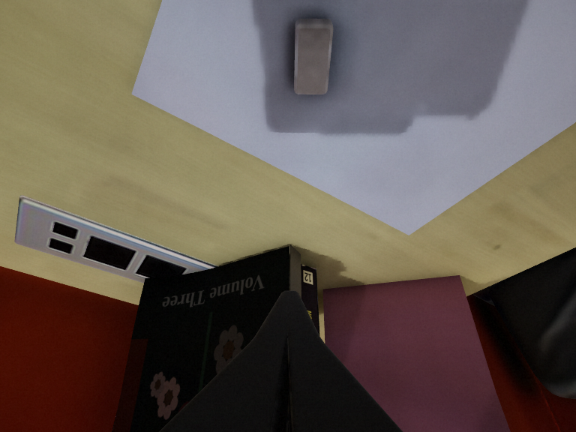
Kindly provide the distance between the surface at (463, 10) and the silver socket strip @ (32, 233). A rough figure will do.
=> 33 centimeters
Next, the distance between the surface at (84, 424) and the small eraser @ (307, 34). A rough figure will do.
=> 35 centimeters
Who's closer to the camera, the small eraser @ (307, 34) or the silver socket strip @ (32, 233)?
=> The small eraser
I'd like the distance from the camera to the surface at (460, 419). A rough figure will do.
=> 24 centimeters
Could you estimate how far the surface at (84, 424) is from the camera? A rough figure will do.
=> 29 centimeters
